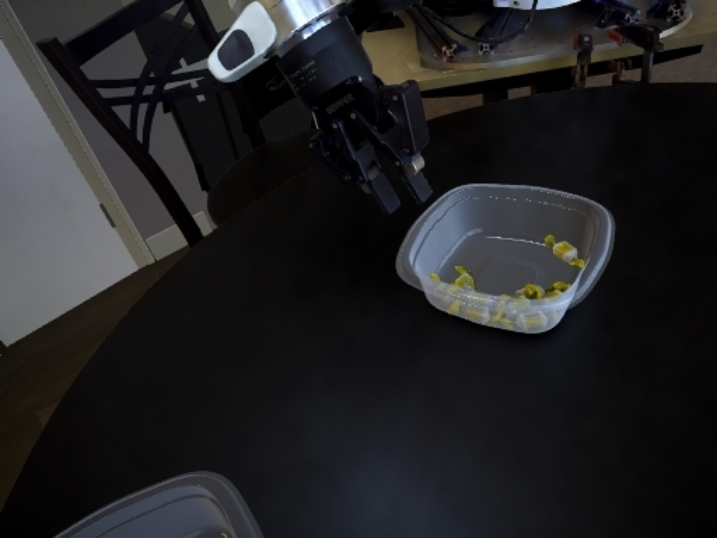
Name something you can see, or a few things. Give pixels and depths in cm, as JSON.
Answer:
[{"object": "sweet", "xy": [562, 250], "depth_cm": 54.0}, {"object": "clear plastic container", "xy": [441, 243], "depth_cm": 56.8}, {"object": "chair", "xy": [245, 180], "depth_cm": 137.7}]

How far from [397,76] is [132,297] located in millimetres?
1307

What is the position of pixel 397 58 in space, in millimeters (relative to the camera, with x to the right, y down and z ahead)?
(71, -389, 1045)

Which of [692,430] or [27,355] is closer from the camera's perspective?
[692,430]

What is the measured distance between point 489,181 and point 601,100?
0.758 ft

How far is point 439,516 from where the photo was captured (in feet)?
1.27

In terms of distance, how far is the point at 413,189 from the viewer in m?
0.52

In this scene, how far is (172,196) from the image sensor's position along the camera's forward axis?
1.27 meters

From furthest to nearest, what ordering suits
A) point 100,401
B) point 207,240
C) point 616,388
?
point 207,240
point 100,401
point 616,388

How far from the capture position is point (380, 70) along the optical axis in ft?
3.33

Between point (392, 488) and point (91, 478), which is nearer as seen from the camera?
point (392, 488)

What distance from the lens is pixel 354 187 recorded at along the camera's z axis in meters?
0.72

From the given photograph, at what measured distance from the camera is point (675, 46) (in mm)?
900

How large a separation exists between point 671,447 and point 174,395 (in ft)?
1.33

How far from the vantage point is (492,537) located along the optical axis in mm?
370

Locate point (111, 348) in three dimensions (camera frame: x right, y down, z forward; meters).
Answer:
(-0.255, 0.082, 0.585)

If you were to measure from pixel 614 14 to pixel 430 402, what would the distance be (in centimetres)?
79.5

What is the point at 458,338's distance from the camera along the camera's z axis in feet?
1.65
